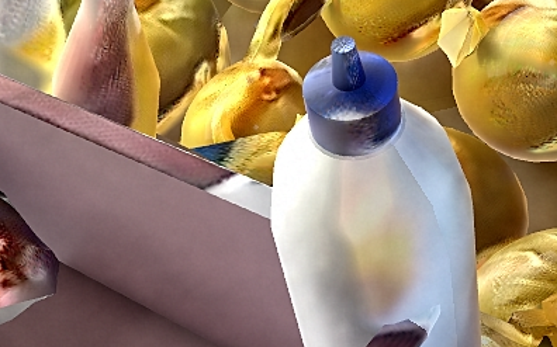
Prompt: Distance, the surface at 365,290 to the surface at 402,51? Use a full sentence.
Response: The distance separating the surface at 365,290 and the surface at 402,51 is roughly 0.433 meters.

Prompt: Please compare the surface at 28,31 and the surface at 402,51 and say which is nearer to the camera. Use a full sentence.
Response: For the surface at 28,31 versus the surface at 402,51, closer to the camera is the surface at 28,31.

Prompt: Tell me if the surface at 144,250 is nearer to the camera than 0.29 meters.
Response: No.

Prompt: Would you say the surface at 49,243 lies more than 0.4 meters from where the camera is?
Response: Yes.

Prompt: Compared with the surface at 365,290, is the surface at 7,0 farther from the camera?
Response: Yes.

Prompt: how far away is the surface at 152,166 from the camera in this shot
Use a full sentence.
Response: The surface at 152,166 lies at roughly 0.519 meters from the camera.

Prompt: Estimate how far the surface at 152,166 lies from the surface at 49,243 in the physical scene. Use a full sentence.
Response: The surface at 152,166 lies at a distance from the surface at 49,243 of about 0.171 meters.

